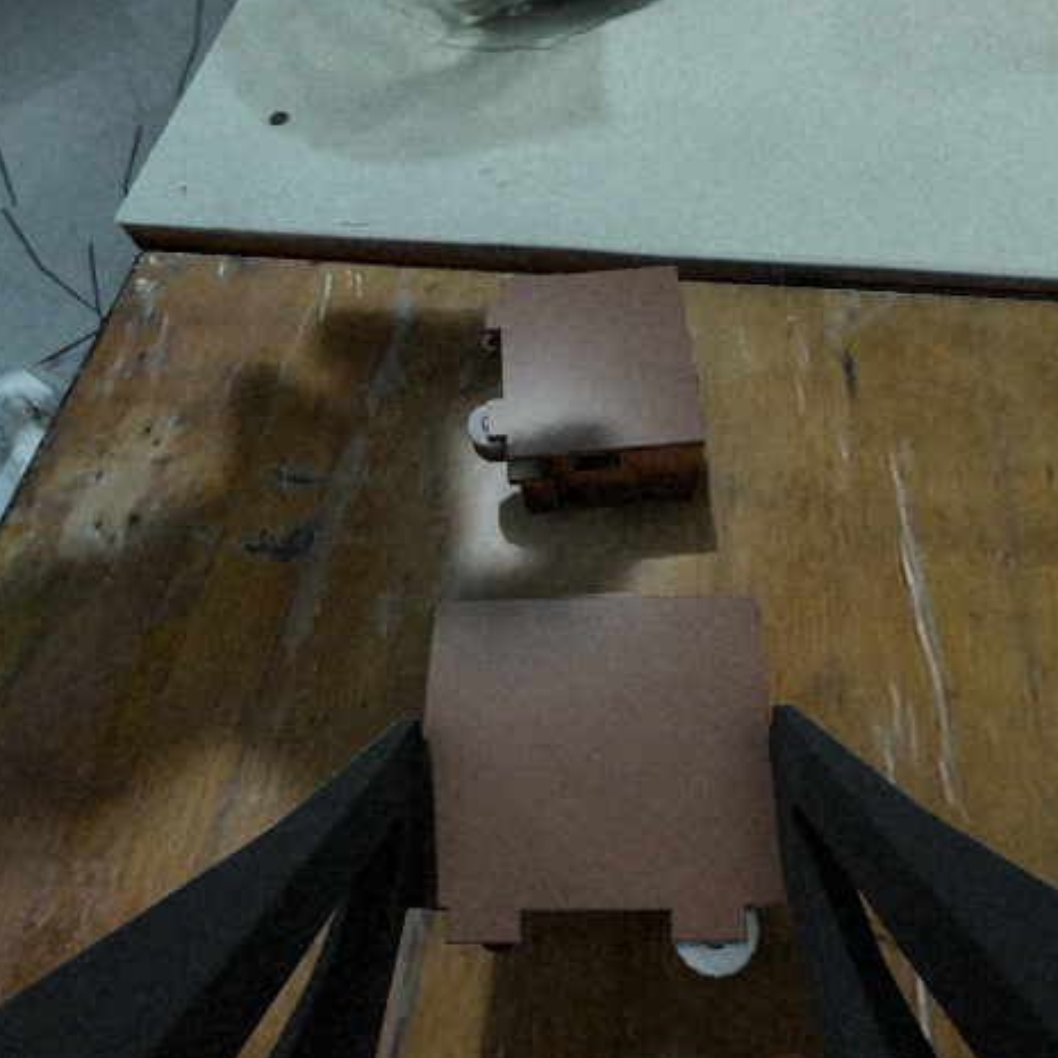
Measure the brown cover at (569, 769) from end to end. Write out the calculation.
Physical span ~ 5.6 cm
Endpoints: (421, 771), (771, 768)
Span in the image = sqrt((771 - 421)**2 + (771 - 768)**2) = 350 px
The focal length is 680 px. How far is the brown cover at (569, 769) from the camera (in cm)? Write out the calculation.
Distance from the camera = focal length * physical span / span in the image = 680 * 5.6 / 350 = 10.9 cm
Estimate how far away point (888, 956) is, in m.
0.144
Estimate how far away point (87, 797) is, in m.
0.162
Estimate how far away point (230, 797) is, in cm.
16.1
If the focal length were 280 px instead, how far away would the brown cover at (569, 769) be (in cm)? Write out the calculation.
Distance from the camera = focal length * physical span / span in the image = 280 * 5.6 / 350 = 4.5 cm
